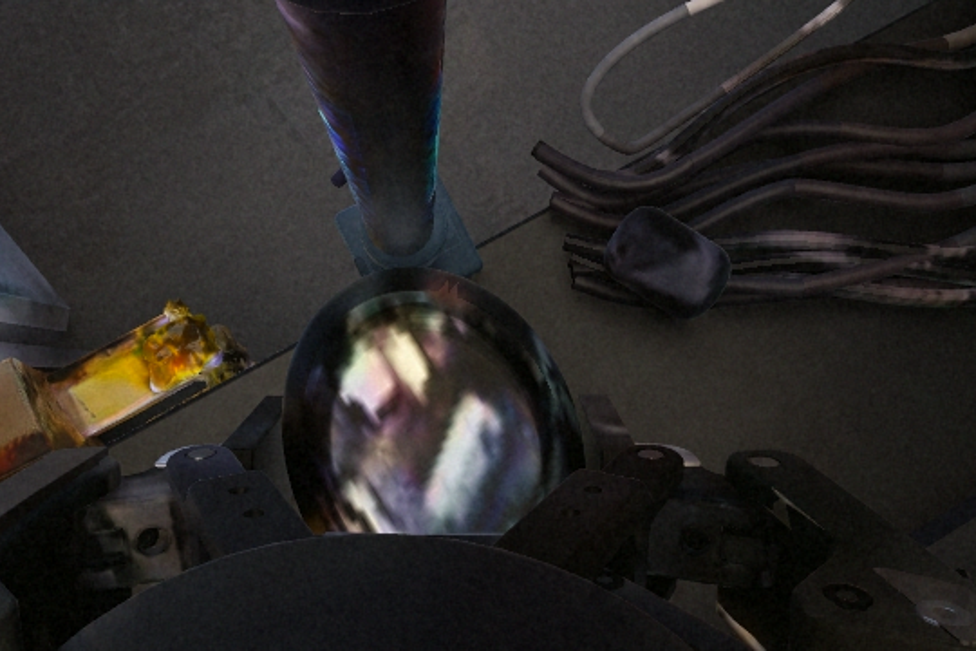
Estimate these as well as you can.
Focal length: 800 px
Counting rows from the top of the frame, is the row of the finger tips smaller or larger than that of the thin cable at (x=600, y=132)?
Larger.
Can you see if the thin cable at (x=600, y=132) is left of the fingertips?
Nope.
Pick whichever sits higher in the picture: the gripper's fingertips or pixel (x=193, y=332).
Pixel (x=193, y=332).
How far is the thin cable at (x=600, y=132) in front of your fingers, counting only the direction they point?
64 millimetres.
